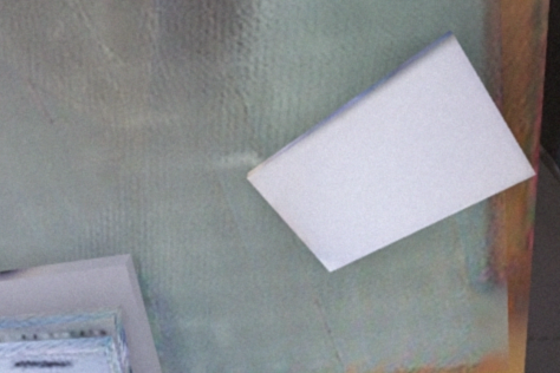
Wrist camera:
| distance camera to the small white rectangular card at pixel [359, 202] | 14.1cm. |
